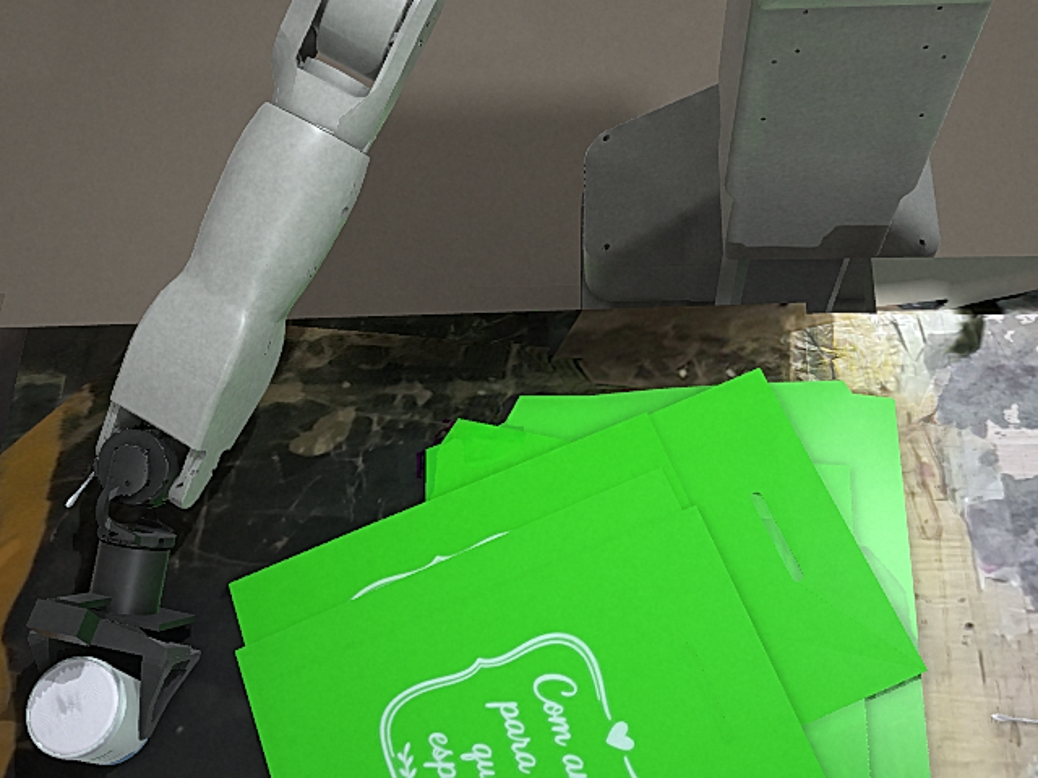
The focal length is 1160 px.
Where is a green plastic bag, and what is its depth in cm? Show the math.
Pixel: (377, 551)
Opposite edges: (232, 595), (669, 459)
Apparent size = √((669 − 232)² + (595 − 459)²) = 458 px
Physical size ≈ 40.0 cm
Distance from the camera = focal length × physical size ÷ apparent size = 1160 × 40.0 ÷ 458 = 101.3 cm
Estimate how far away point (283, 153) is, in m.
0.904
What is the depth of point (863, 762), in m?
0.892
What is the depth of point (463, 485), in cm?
102.8
